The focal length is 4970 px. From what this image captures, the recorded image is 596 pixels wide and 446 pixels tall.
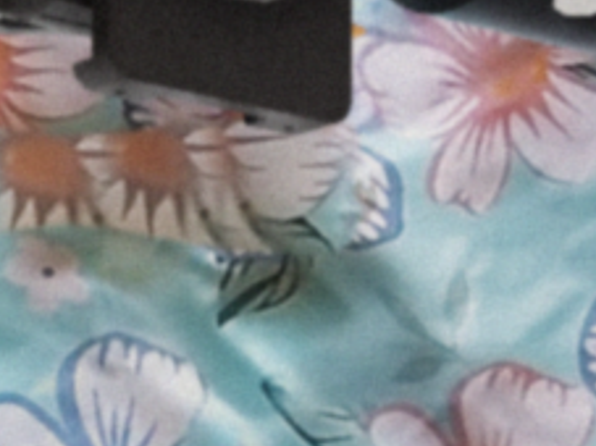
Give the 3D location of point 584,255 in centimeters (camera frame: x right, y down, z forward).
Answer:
(6.8, 0.8, 118.8)

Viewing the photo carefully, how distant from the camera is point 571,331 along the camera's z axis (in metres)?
1.184

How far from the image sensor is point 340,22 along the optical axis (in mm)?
1068

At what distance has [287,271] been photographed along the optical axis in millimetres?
1183

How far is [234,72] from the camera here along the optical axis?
41.23 inches

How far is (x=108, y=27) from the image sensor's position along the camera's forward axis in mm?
1028

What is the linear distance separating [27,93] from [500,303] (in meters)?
0.123

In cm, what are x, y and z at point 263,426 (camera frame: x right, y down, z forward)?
(-0.8, 4.8, 117.0)

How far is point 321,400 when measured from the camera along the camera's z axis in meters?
1.173

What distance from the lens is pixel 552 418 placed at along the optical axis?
1.181 m

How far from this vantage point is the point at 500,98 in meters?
1.194

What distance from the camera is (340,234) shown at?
118.8 centimetres

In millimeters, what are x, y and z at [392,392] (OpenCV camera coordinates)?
(22, 40, 1173)
